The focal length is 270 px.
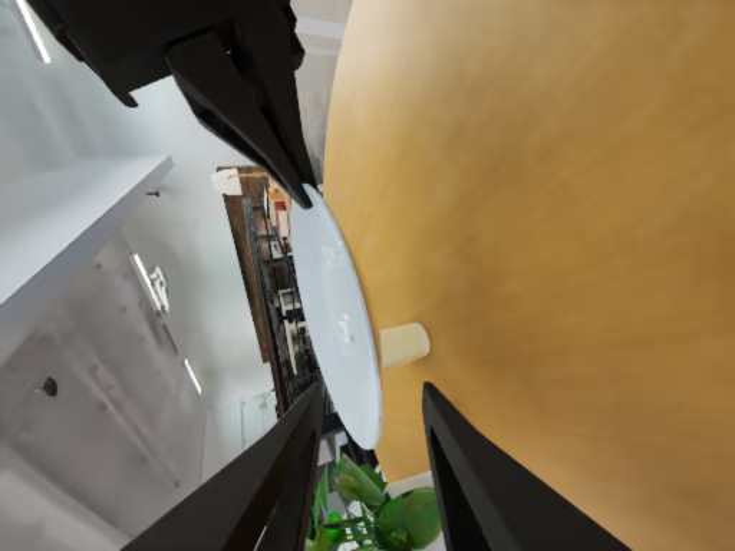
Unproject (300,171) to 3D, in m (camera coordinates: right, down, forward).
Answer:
(-0.034, -0.054, 0.140)

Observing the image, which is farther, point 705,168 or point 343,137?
point 343,137

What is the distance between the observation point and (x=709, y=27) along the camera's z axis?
115 millimetres

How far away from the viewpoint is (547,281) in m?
0.202

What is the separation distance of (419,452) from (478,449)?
0.490 meters

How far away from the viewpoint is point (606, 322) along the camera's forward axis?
17.1cm

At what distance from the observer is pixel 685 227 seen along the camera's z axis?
0.133 metres

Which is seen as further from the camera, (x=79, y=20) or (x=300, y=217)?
(x=300, y=217)

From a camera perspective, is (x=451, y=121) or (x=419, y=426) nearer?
(x=451, y=121)

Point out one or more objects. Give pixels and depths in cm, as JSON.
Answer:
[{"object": "white dish", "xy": [330, 289], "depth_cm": 19.1}]

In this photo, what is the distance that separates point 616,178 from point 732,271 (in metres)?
0.066

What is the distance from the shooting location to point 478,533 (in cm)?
7.4

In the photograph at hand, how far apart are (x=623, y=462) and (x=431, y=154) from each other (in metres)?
0.298

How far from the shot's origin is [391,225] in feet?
1.354

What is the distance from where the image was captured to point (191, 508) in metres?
0.048

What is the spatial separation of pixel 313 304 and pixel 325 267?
5.2 centimetres

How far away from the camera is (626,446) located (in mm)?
174

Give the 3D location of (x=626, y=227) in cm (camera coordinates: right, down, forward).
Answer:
(14.6, -2.7, 15.3)
